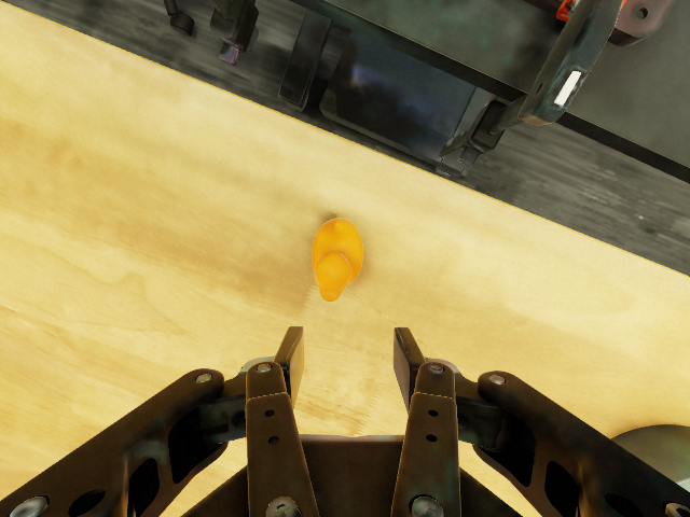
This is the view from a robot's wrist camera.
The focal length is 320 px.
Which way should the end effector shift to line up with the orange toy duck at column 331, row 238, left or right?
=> Left, no doubt.
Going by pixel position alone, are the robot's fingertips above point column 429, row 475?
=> Yes.
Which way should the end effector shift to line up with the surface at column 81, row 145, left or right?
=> Left, no doubt.
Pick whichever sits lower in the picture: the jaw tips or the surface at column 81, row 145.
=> In the picture, the jaw tips appear lower than the surface at column 81, row 145.
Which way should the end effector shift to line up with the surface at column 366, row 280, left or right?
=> Right, no doubt.
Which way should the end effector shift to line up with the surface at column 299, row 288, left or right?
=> Left, no doubt.
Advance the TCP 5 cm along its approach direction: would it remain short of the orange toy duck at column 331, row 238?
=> yes
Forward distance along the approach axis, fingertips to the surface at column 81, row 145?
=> Close to 102 mm.
